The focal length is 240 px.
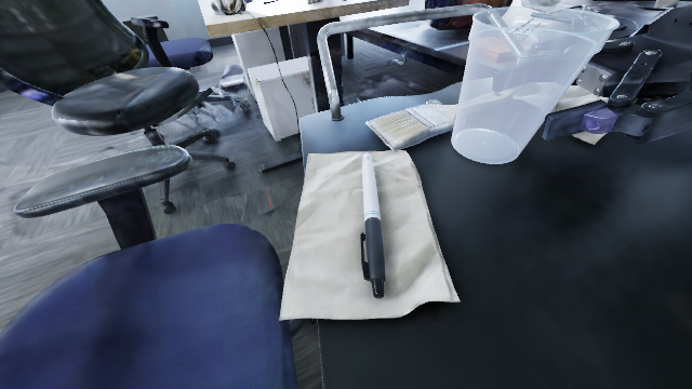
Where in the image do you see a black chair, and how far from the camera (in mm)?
(89, 67), 1095 mm

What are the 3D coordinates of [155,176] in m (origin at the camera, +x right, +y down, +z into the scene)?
(-0.318, -0.030, 0.402)

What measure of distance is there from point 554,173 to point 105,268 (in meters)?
0.692

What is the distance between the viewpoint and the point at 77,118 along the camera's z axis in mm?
854

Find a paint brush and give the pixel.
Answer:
[396, 131]

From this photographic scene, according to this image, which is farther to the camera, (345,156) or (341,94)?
(341,94)

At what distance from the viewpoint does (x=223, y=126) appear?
68.73 inches

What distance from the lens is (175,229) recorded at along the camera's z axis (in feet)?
3.638

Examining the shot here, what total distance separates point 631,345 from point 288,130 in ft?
5.314

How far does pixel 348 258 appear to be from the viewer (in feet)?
0.556

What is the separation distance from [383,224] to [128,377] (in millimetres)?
415

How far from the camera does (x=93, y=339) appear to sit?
0.360m

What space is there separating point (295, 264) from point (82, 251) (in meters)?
1.430

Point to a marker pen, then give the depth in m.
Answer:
[374,212], 0.181 m

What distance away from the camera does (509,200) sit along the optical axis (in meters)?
0.204

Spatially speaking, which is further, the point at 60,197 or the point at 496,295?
the point at 60,197

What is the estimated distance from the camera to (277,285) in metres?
0.423

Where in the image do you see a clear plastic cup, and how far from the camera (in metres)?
(523, 90), 0.179 metres

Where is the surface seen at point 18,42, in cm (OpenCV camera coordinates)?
(-126.6, -58.8, 93.4)

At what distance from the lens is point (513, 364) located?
126 millimetres

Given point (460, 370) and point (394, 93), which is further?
point (394, 93)
